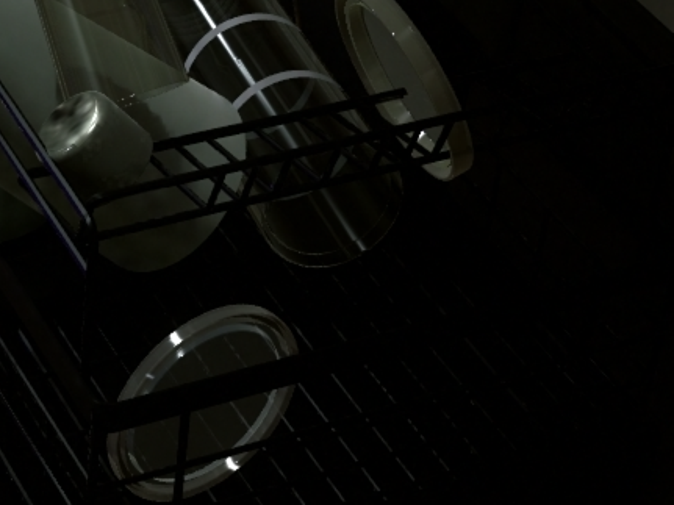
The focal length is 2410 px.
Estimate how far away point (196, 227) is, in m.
1.043
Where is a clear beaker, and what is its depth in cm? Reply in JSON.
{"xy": [83, 10], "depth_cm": 91.3}
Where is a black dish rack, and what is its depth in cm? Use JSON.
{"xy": [391, 368], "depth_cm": 108.2}
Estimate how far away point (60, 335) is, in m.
1.090
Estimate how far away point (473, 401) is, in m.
1.046
